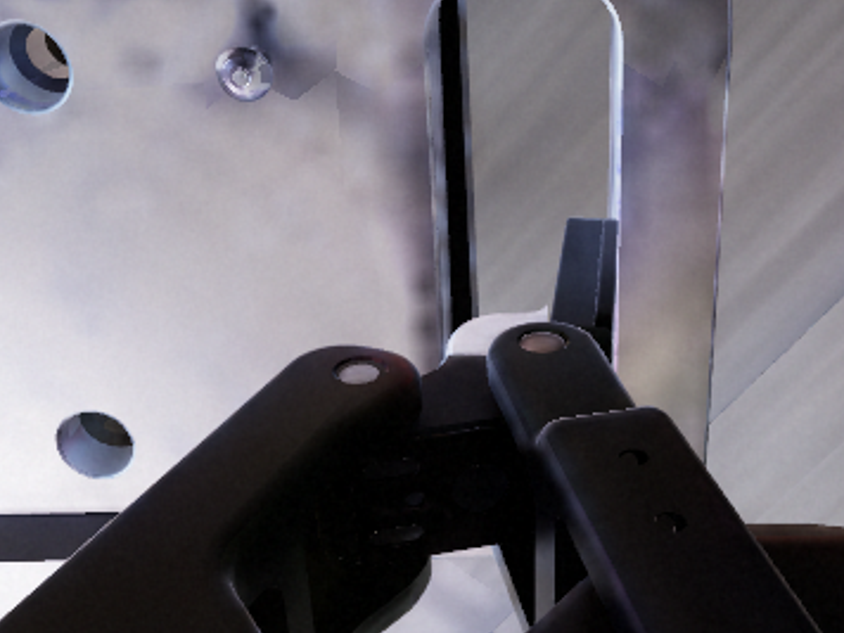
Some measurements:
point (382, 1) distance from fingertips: 7.2 cm
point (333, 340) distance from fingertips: 7.9 cm
